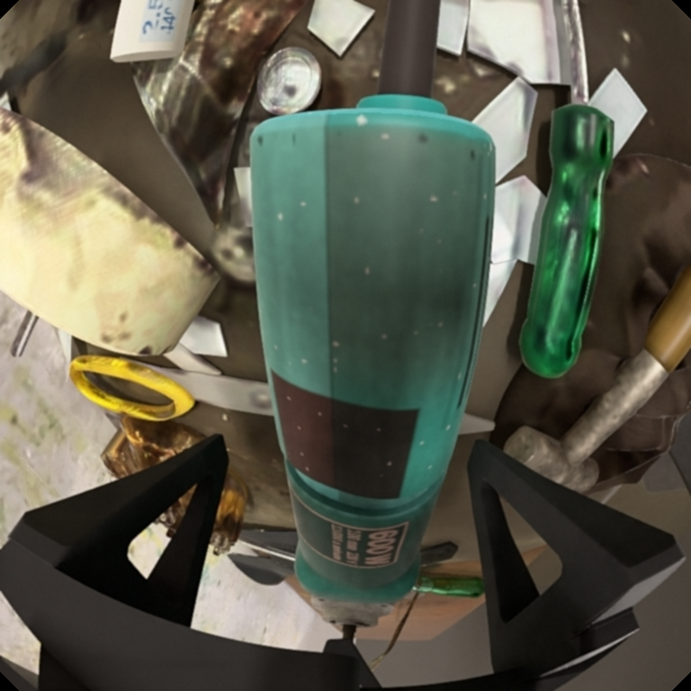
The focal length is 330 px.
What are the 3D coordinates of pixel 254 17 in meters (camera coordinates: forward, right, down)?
(0.068, -0.031, -0.111)

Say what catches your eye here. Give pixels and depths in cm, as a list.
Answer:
- yellow scissors (188, 383): 16.6 cm
- green screwdriver (577, 198): 7.7 cm

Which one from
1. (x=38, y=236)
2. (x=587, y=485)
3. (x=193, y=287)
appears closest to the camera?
(x=38, y=236)

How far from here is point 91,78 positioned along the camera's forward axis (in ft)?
0.26

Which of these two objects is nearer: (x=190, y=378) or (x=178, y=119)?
(x=178, y=119)

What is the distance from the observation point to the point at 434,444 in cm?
7.9

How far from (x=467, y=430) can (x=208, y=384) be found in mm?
141

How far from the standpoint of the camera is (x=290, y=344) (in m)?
0.07

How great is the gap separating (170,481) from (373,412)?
56 mm

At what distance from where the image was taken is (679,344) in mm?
84

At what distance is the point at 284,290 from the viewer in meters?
0.06

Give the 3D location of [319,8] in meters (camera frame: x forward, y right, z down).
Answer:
(0.067, -0.008, -0.112)

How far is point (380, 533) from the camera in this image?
0.10 m

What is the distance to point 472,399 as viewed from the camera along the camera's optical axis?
15.5cm

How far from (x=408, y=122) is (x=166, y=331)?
0.07m

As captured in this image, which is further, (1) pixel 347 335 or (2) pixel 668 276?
(2) pixel 668 276

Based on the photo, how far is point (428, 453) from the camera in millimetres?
80

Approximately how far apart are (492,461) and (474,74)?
4.99 inches
